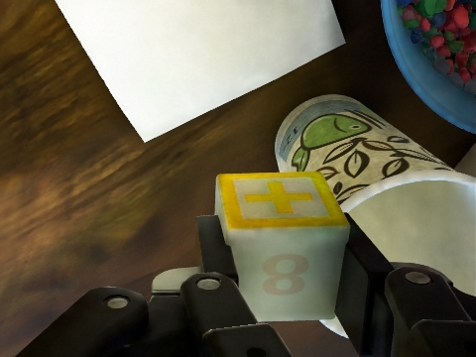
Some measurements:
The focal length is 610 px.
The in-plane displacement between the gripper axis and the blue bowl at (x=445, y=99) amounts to 4.0 inches to the right and 0.7 inches up.
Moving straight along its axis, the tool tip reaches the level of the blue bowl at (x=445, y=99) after 4.5 inches.
